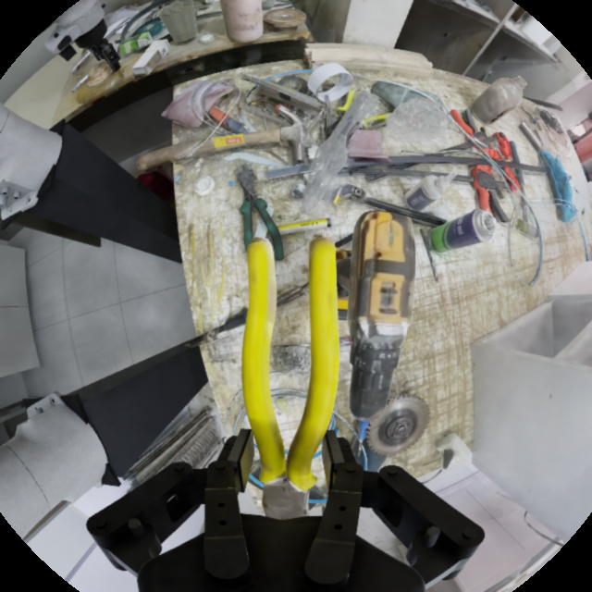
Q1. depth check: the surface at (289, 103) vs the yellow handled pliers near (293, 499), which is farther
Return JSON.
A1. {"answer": "surface at (289, 103)"}

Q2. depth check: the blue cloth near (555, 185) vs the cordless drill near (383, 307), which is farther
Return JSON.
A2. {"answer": "blue cloth"}

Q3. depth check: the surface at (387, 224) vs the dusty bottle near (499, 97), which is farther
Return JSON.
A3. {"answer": "dusty bottle near (499, 97)"}

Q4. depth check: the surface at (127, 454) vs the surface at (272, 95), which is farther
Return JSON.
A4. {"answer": "surface at (272, 95)"}

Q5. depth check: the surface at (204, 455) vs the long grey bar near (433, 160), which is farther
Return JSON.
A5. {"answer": "surface at (204, 455)"}

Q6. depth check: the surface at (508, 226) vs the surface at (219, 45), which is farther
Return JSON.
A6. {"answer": "surface at (508, 226)"}

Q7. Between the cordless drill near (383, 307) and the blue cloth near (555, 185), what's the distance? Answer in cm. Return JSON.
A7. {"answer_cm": 80.2}

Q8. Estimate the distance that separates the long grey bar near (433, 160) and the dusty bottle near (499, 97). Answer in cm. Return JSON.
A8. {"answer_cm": 30.3}

